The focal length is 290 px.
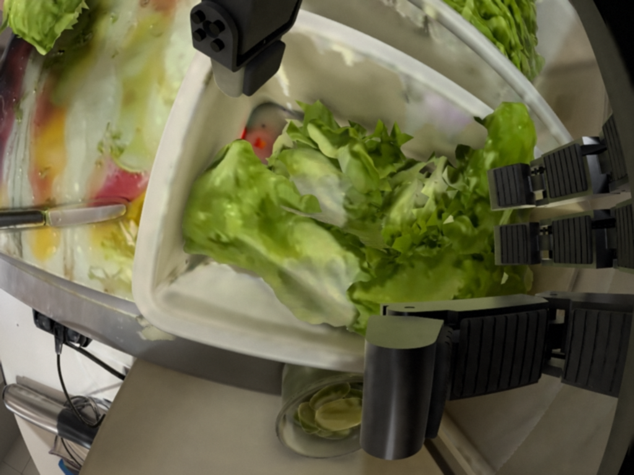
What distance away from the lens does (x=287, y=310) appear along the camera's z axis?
0.596 ft

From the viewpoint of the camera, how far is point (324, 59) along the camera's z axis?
0.455 feet

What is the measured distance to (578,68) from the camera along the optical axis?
20.2 centimetres

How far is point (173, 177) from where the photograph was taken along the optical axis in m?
0.118

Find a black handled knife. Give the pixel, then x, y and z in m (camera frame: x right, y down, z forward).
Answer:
(7, 221), at (-0.316, -0.017, 0.170)

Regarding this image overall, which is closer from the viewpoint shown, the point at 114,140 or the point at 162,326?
the point at 162,326

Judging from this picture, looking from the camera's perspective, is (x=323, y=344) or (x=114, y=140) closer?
(x=323, y=344)

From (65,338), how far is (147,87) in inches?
11.82

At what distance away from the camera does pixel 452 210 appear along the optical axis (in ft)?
0.669

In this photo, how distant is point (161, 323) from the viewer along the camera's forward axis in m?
0.130

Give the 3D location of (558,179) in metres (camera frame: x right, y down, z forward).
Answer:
(0.110, -0.026, 0.097)

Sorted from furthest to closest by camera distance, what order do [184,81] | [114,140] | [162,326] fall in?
[114,140]
[162,326]
[184,81]

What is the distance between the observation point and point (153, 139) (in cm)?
20.7

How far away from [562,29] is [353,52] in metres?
0.294

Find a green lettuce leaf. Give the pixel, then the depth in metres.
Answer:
[360, 168], 0.157 metres

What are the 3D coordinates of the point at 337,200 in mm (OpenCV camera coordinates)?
(13, -24, 186)

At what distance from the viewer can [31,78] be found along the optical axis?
0.157 m

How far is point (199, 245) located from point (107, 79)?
0.190 meters

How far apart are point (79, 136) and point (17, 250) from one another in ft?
0.493
